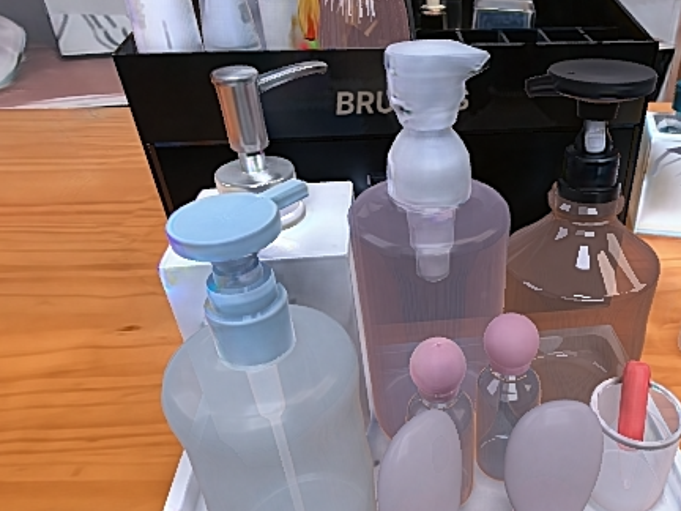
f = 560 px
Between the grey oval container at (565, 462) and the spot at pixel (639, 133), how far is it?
Somewhere around 22.4 cm.
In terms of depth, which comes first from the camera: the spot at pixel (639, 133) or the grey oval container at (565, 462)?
Going with the grey oval container at (565, 462).
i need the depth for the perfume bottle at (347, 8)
I'd say 31.5 cm.
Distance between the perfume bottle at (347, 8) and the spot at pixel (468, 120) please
Somewhere around 9.0 cm.
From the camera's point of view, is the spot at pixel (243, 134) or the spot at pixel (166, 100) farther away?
The spot at pixel (166, 100).
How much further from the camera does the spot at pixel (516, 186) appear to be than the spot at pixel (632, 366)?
11.0 cm, approximately.
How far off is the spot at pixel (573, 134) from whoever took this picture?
33.0 cm or so.
